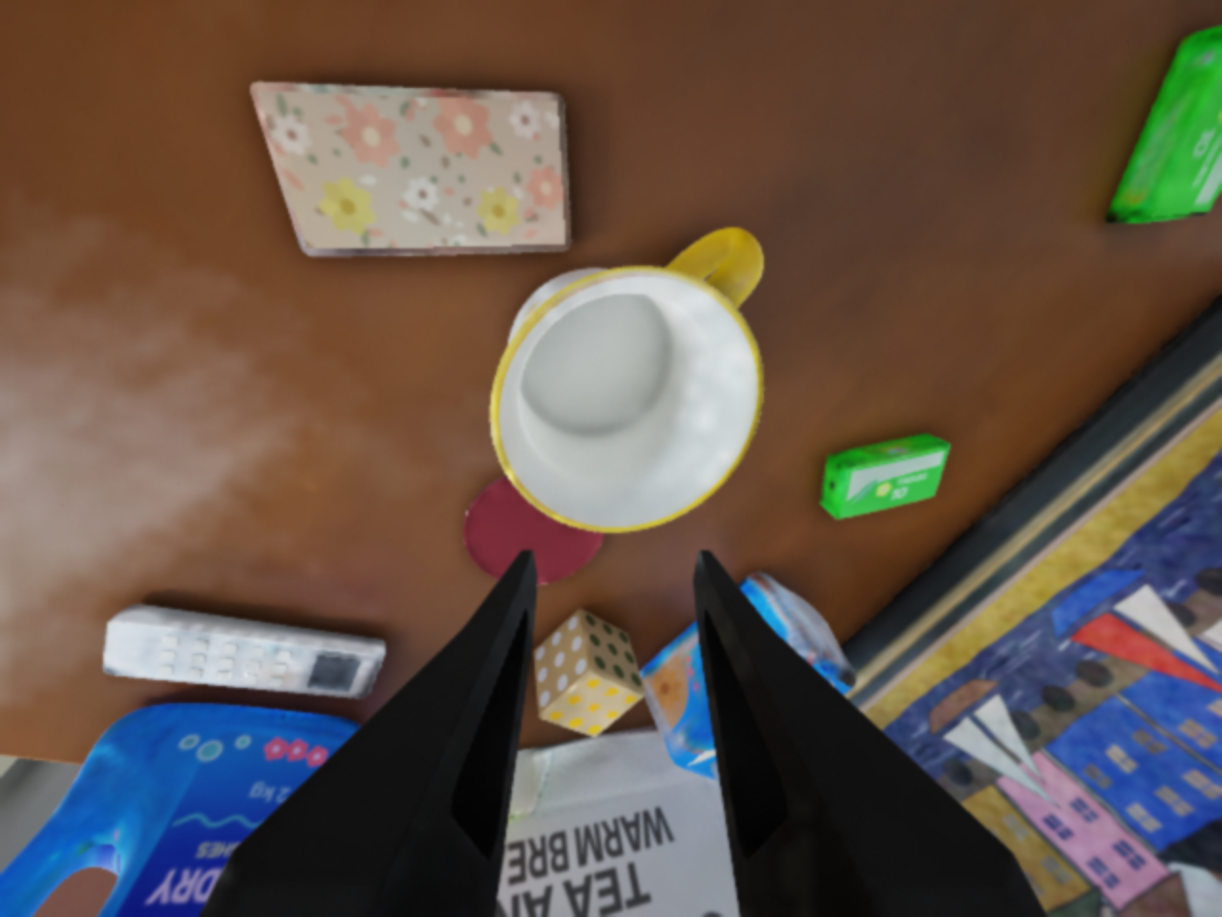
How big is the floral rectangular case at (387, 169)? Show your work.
Real span ≈ 10.6 cm
Opposite edges: (275, 169), (567, 169)
Span in the image = 567 − 275 = 292 px
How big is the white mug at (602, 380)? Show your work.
Real span ≈ 9.7 cm
Opposite edges: (495, 380), (763, 380)
Span in the image = 763 − 495 = 268 px
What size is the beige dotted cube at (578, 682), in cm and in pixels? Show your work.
Real span ≈ 8.3 cm
Opposite edges: (540, 718), (627, 637)
Span in the image = √((627 − 540)² + (718 − 637)²) = 119 px
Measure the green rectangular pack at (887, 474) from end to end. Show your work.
Real span ≈ 8.5 cm
Opposite edges: (821, 489), (944, 462)
Span in the image = √((944 − 821)² + (489 − 462)²) = 126 px
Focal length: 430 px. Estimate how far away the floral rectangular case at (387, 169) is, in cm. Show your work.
Depth = focal length × real span ÷ span in the image = 430 × 10.6 ÷ 292 = 15.6 cm
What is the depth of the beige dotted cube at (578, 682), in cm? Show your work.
Depth = focal length × real span ÷ span in the image = 430 × 8.3 ÷ 119 = 30.0 cm
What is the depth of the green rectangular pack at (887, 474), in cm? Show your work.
Depth = focal length × real span ÷ span in the image = 430 × 8.5 ÷ 126 = 29.0 cm
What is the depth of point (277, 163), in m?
0.155
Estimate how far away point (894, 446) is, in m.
0.300
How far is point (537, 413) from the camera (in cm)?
22.9
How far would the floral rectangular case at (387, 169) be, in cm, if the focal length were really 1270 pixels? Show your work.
Depth = focal length × real span ÷ span in the image = 1270 × 10.6 ÷ 292 = 46.1 cm
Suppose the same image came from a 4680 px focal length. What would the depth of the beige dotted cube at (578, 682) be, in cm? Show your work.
Depth = focal length × real span ÷ span in the image = 4680 × 8.3 ÷ 119 = 326.4 cm
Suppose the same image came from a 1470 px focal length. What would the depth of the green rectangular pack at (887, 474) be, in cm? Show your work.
Depth = focal length × real span ÷ span in the image = 1470 × 8.5 ÷ 126 = 99.2 cm
